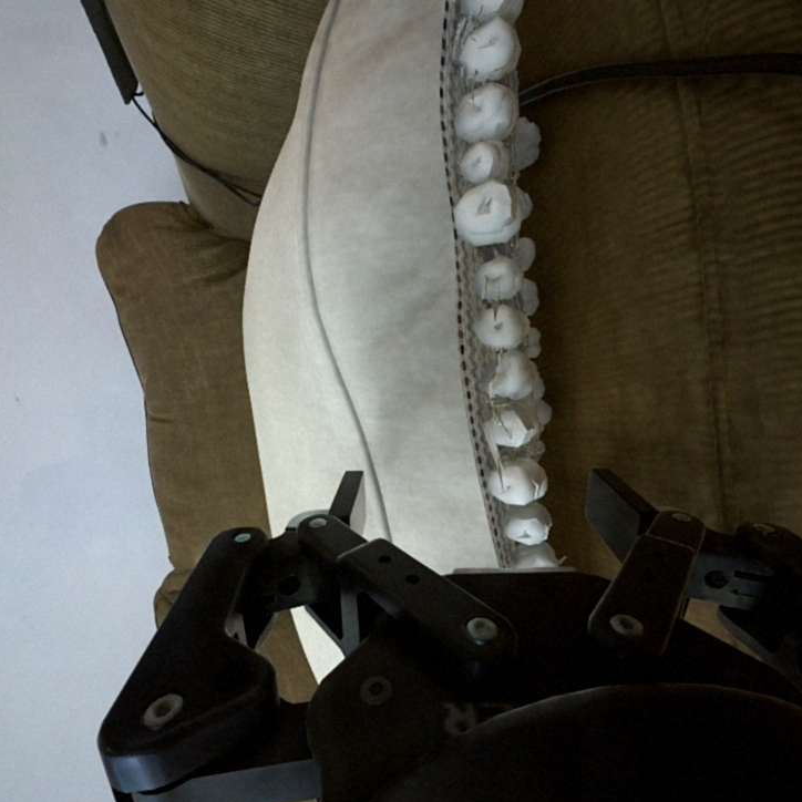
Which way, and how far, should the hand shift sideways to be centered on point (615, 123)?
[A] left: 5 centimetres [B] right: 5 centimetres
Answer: B
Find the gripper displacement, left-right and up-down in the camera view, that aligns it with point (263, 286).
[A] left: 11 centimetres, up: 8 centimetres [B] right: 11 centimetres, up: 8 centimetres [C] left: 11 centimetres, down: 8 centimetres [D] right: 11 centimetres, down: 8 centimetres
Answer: A
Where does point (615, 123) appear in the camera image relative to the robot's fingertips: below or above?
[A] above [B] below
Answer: A
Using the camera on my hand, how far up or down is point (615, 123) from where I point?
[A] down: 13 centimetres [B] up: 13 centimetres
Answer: B
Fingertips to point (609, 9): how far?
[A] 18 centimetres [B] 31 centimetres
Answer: A
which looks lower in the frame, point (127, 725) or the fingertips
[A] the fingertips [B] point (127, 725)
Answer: B
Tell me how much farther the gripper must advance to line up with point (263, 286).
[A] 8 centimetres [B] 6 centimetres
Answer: A
